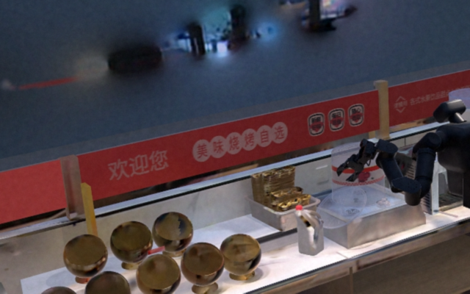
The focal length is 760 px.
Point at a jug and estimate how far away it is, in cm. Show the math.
Position in the image: (313, 229)
Edge pixels: (307, 210), (313, 255)
Apparent size = sqrt((313 - 307)**2 + (255 - 210)**2) = 45 px
Actual size ~ 23.8 cm
Distance = focal length * actual size / apparent size = 760 * 23.8 / 45 = 402.0 cm
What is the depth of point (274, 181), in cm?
409.1
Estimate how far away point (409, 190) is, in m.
3.54
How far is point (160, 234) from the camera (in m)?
3.93
